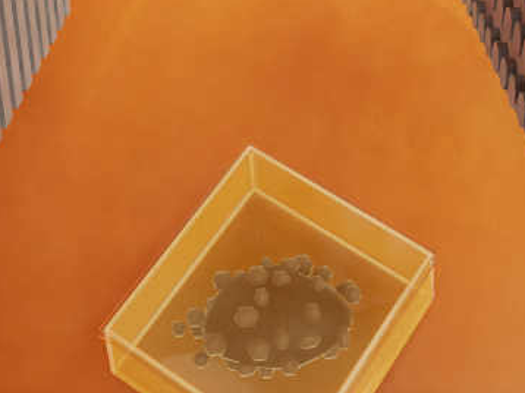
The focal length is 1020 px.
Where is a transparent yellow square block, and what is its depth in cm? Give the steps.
Pixel: (332, 310)
Opposite edges: (165, 245), (382, 381)
Size in the image = sqrt((382 - 165)^2 + (381 - 245)^2) = 256 px
True size ≈ 3.1 cm
Depth = focal length * true size / size in the image = 1020 * 3.1 / 256 = 12.4 cm
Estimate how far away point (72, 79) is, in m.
0.153
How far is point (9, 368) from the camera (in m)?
0.131
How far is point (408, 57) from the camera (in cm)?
15.5
